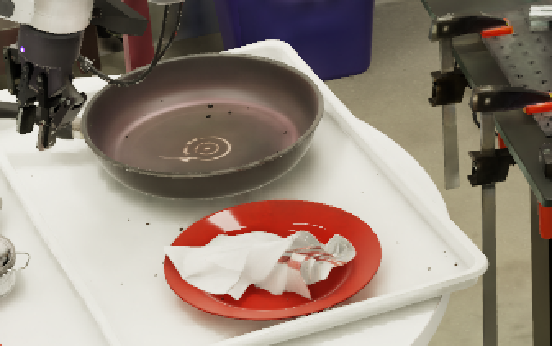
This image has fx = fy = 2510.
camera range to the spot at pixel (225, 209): 3.05 meters
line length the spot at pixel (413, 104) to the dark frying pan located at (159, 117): 1.49 meters
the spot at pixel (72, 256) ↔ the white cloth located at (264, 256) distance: 0.26 meters
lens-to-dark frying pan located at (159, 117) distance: 3.30 meters
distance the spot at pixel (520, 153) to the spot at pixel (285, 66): 0.40 meters
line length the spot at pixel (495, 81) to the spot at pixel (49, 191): 0.58 meters
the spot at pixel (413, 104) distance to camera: 4.73 meters
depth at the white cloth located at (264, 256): 2.92 meters
